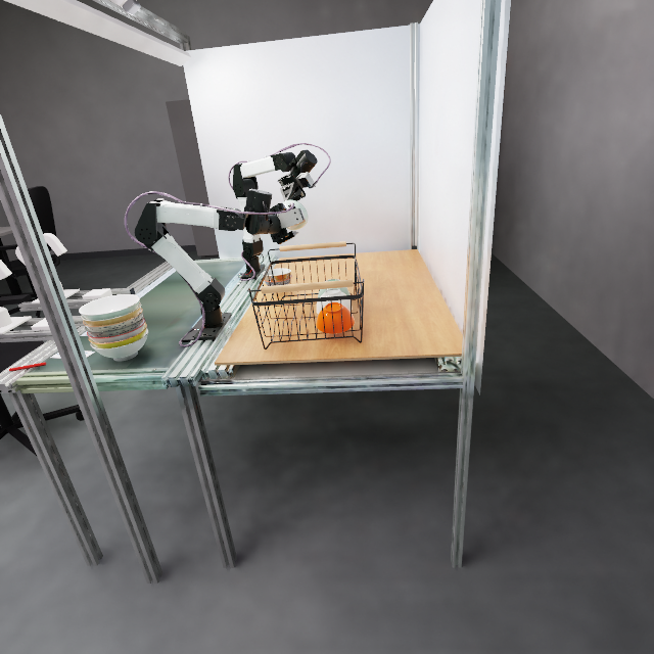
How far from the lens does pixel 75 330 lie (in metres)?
1.077

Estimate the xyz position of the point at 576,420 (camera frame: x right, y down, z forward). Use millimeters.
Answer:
(1175, 440, 2006)

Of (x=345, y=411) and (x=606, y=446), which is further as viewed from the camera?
(x=345, y=411)

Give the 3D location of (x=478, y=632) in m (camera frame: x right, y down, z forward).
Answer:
(0.430, 0.865, 1.209)

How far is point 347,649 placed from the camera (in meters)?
1.196

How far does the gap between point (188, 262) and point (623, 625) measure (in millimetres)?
1632

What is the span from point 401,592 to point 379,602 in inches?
2.98

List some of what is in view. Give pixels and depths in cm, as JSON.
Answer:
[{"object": "white bowl", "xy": [112, 353], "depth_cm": 120.9}, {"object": "black wire dish rack", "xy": [289, 289], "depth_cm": 112.4}]

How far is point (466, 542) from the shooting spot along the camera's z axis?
1.472m

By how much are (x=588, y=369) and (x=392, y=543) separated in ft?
5.306

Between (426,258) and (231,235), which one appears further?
(231,235)

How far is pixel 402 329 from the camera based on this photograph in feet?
4.252

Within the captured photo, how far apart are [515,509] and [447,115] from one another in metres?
1.398

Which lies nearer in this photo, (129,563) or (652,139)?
(129,563)

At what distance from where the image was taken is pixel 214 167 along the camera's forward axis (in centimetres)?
211.1

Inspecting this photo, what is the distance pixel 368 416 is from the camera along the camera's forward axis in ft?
7.107

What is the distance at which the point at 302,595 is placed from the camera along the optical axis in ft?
4.422

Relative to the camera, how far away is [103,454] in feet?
3.977
